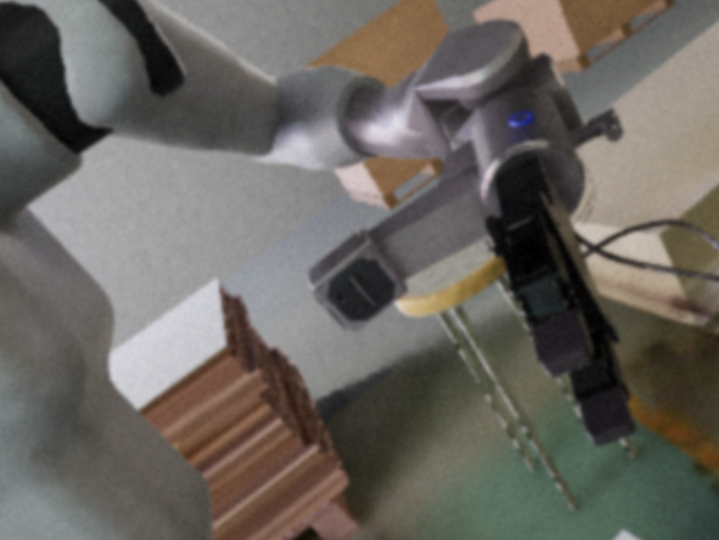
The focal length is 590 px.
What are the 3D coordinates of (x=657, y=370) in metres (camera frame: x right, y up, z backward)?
(0.818, -0.276, -1.533)

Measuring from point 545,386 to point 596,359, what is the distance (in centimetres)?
163.0

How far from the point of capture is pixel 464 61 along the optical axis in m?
0.40

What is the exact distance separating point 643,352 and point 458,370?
70.1cm

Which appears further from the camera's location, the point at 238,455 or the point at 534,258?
the point at 238,455

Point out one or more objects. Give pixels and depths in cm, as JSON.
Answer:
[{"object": "stool", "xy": [467, 276], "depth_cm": 112.1}]

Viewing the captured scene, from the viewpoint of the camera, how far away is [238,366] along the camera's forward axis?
1561 millimetres

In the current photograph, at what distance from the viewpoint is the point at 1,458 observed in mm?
329

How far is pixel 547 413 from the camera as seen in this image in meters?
1.65

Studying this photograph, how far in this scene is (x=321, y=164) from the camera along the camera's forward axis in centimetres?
58.5

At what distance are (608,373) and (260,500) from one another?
157.4 cm

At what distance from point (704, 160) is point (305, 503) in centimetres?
143.2

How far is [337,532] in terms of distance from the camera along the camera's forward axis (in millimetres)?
1701

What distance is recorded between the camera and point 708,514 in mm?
1103

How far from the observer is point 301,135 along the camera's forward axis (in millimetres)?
569

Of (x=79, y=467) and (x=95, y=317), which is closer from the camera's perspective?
(x=79, y=467)

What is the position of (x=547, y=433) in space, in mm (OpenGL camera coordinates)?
(531, -459, -1582)

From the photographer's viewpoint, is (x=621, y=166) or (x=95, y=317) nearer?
(x=95, y=317)
